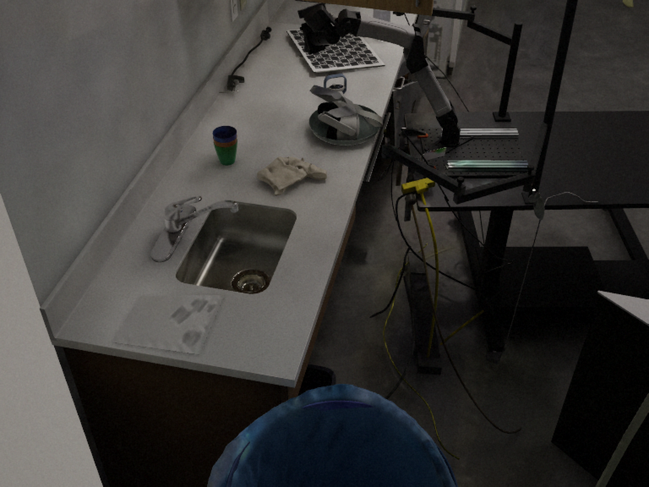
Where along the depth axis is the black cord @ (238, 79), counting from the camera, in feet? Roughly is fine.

9

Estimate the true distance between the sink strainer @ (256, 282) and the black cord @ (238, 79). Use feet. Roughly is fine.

3

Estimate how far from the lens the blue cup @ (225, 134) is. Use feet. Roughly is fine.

8

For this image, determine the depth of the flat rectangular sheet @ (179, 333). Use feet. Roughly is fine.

6

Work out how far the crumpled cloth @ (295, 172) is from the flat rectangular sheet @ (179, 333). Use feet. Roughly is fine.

2

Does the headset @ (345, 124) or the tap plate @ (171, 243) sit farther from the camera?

headset

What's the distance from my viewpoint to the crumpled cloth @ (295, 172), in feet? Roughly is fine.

8

